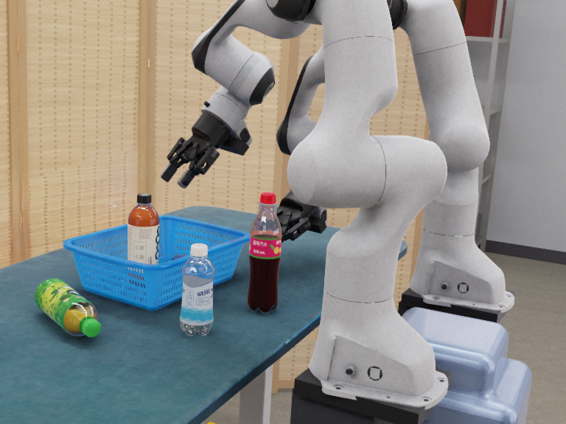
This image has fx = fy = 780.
I'd like the distance from the camera to the clear water bottle seen at column 200, row 278. Give it in centimeters. Number only.
138
Which object, point column 35, row 174 or the green tea bottle seen at column 46, row 293, has more distance to the camera?
point column 35, row 174
Depth to the soda bottle seen at column 258, row 298, please. Give it in centimeters. Number only.
154
please estimate depth for the blue basket seen at column 172, row 285
Give it in centimeters. Number only.
155
